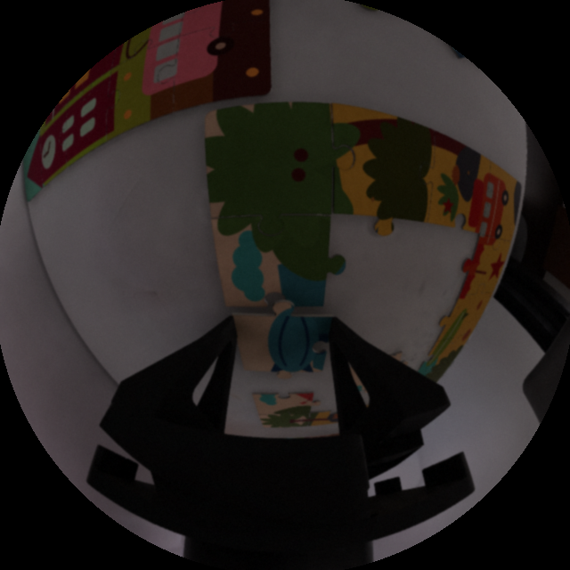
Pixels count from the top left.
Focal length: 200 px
Am I right that point [370, 438] is closer to the camera than point [314, 232], or not? Reply YES or NO. -> YES
Am I right that point [299, 281] is closer to the camera than point [238, 207], or not? Reply YES or NO. -> NO
Check whether the distance from the camera to point [454, 143] exceeds 0.03 metres. Reply YES or NO. -> YES
